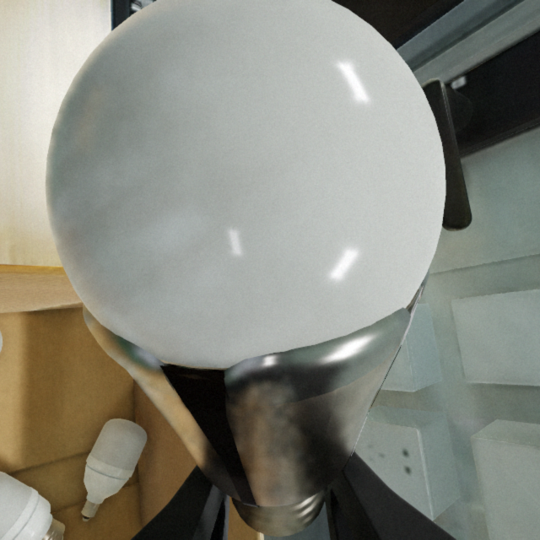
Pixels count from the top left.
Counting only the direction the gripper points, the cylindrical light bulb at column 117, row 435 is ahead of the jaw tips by 0.22m.
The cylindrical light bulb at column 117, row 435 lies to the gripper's left.
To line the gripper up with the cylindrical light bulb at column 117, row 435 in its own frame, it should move 0.15m to the left and 0.20m down.
